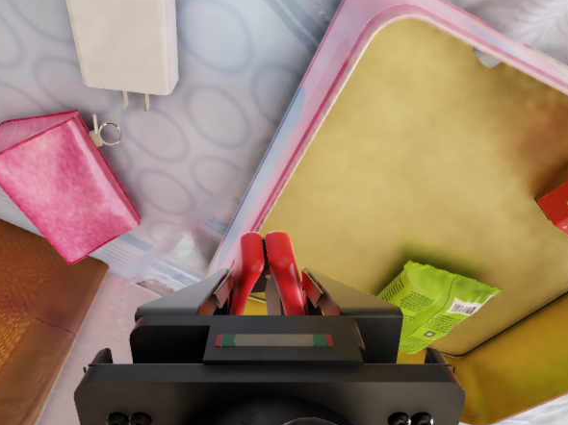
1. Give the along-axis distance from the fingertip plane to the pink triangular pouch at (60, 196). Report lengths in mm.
58 mm
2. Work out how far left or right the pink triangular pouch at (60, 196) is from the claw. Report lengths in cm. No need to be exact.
13 cm left
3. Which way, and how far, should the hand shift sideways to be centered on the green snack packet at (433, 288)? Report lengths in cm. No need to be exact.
13 cm right
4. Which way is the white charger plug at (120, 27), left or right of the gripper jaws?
left
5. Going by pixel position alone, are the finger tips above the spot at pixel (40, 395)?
yes
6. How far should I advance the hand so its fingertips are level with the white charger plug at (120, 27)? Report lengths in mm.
34 mm
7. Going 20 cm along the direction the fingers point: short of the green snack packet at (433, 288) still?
no
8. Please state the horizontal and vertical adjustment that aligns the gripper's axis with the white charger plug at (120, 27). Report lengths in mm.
72 mm left and 123 mm up
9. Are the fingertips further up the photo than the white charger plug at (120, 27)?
no
